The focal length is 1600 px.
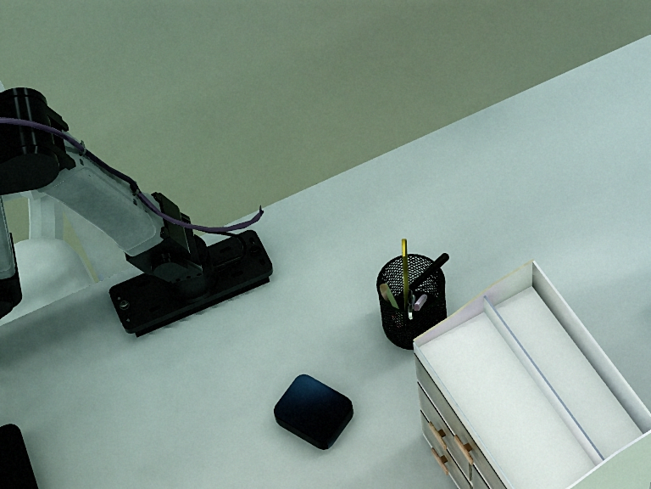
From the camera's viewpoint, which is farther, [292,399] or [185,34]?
[185,34]

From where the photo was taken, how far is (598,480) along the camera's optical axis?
1.60 metres

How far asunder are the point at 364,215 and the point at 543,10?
1.22 meters

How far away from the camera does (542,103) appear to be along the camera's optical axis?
212.2 cm

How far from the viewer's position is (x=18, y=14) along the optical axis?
326.6 cm

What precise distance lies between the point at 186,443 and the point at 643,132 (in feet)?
2.35

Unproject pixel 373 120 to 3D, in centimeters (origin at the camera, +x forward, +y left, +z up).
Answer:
(303.9, -9.1, 23.6)

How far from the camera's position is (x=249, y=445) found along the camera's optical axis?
6.227ft

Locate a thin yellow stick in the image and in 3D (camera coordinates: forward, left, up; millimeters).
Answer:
(404, 261), at (1898, -94, -21)

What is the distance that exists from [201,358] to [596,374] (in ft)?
1.73

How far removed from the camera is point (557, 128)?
209.8cm

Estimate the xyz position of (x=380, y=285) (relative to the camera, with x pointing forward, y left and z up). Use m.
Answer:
(1.901, -0.065, -0.049)

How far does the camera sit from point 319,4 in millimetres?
3203

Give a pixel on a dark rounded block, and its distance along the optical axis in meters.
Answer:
[313, 406], 1.882 meters

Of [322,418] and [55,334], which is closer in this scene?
[322,418]

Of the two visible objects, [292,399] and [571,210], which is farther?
[571,210]

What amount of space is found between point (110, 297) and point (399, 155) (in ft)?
1.37

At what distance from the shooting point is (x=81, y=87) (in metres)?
3.15

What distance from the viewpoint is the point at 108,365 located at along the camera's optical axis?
197.4 cm
